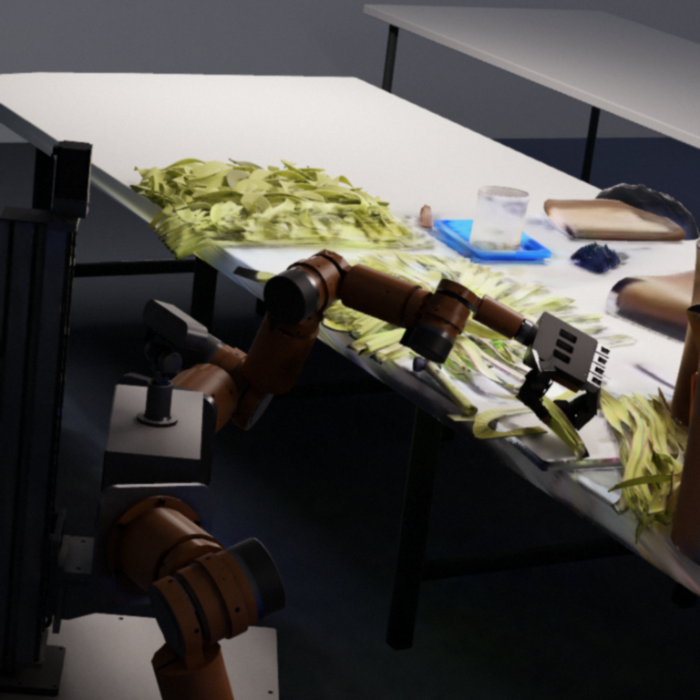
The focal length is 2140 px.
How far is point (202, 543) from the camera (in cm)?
332.7
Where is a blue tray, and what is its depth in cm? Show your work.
Location: (460, 236)
Edges: (439, 231), (550, 257)
Apparent size = sqrt((550 - 439)^2 + (257 - 231)^2) = 114 px
Physical size ≈ 29.7 cm
Depth = focal length * physical size / apparent size = 2140 * 29.7 / 114 = 557.5 cm
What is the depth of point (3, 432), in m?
3.663
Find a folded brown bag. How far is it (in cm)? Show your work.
Location: (643, 222)
Edges: (545, 212), (688, 212)
Apparent size = 688 - 545 = 143 px
Physical size ≈ 39.3 cm
Depth = focal length * physical size / apparent size = 2140 * 39.3 / 143 = 588.1 cm
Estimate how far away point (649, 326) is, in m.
4.836
